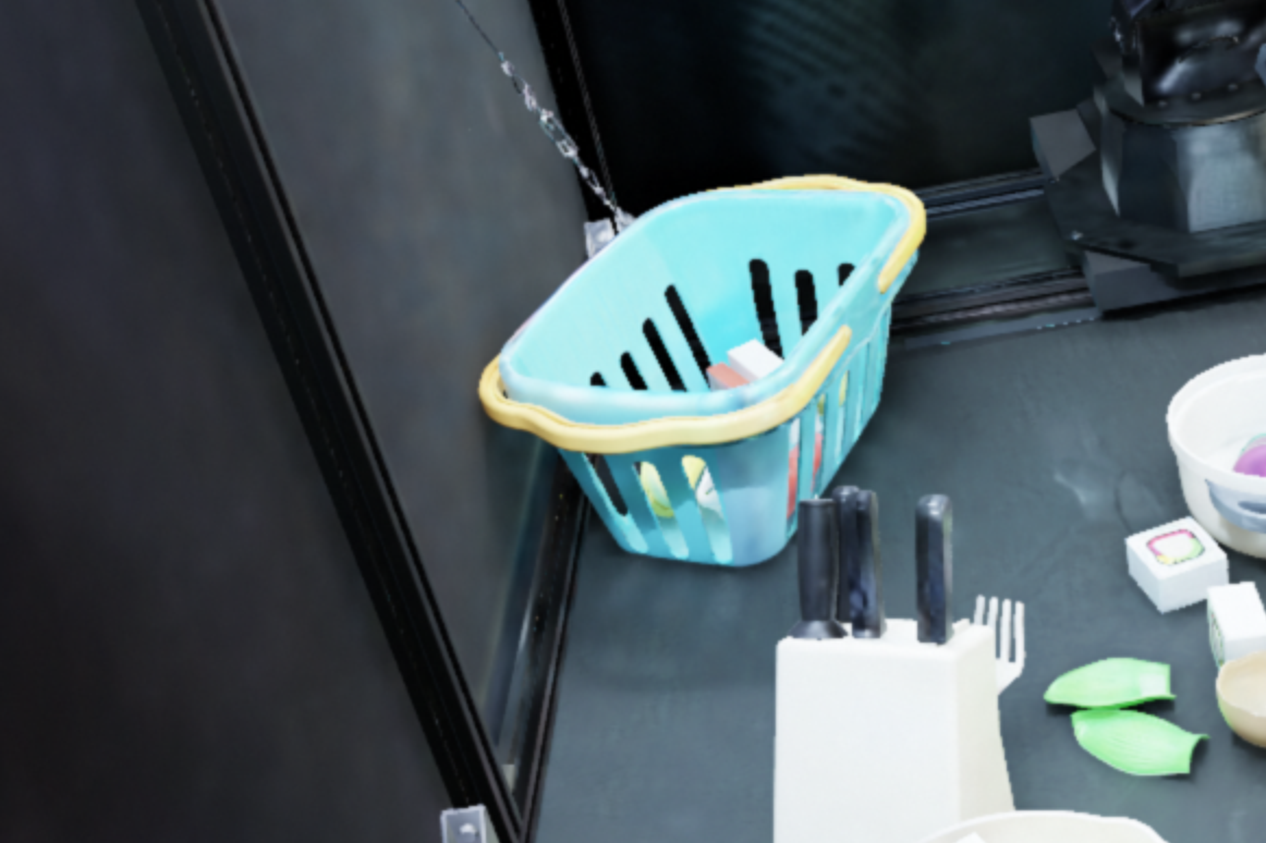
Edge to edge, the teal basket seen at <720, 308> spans 261 mm.
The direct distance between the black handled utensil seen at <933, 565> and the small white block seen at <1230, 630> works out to 191 mm.
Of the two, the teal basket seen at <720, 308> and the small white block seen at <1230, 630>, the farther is the teal basket.
